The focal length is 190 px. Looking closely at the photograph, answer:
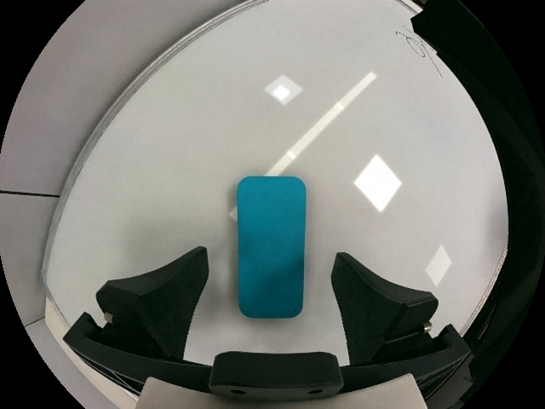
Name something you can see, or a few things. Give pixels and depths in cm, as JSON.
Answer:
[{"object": "blue rounded slab", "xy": [269, 275], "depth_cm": 13.1}]

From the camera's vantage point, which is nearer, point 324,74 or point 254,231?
point 254,231

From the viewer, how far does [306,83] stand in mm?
151

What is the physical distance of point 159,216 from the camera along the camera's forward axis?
0.484 ft

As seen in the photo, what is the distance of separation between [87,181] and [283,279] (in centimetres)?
24.0

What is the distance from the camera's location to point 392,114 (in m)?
0.15

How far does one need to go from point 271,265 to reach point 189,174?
99 mm

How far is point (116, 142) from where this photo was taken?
0.15 m

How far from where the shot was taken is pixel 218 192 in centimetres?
14.9

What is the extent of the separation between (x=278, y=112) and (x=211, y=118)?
5.9 centimetres

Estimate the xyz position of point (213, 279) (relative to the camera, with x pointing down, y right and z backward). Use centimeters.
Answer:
(6.4, -5.0, -14.7)

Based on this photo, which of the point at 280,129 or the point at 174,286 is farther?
the point at 280,129

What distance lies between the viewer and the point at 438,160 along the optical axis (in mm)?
152

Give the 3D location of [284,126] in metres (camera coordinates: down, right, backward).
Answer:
(-0.065, 0.010, -0.150)

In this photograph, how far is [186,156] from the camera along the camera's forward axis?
0.488ft

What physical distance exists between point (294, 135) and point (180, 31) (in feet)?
0.66

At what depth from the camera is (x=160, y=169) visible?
148mm

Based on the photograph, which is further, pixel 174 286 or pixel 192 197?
pixel 192 197
